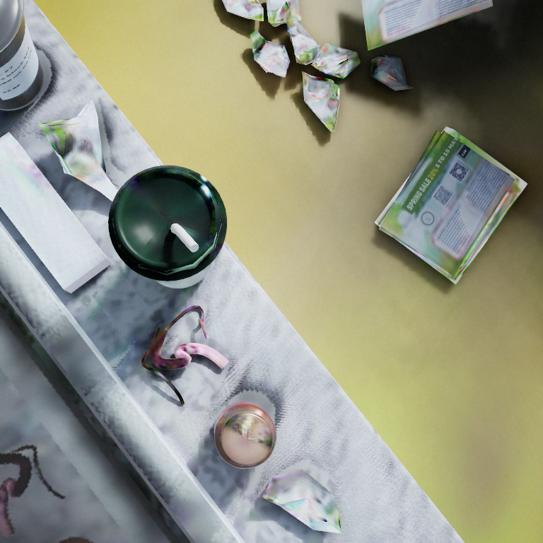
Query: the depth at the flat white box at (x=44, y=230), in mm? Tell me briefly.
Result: I'd say 543 millimetres.
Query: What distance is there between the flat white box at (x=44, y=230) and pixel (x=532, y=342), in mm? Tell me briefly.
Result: Around 553 millimetres, point to point.
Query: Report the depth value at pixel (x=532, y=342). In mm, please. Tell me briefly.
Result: Maybe 773 millimetres.
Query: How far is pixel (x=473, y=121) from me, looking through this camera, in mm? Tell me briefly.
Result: 805 millimetres.
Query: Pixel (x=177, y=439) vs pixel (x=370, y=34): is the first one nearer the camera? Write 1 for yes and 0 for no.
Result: 1
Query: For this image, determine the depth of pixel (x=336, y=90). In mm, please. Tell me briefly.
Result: The depth is 790 millimetres.
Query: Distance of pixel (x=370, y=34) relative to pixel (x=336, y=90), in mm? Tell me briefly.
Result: 74 millimetres
